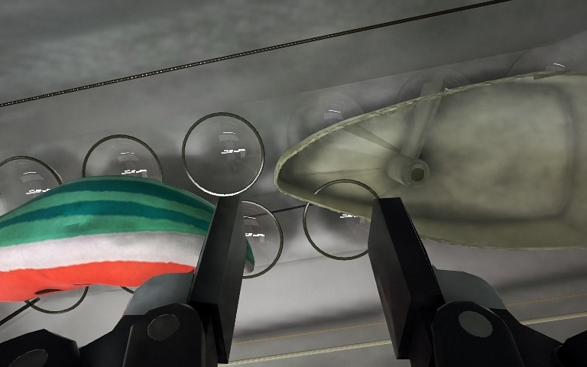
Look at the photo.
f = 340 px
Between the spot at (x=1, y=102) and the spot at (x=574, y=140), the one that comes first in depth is the spot at (x=574, y=140).
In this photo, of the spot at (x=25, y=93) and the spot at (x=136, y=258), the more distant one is the spot at (x=25, y=93).
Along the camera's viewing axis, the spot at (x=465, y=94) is one hundred fifty-seven millimetres out.
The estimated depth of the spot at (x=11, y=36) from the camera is one hundred thirty-six millimetres.
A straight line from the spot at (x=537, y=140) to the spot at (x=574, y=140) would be fifteen millimetres long.
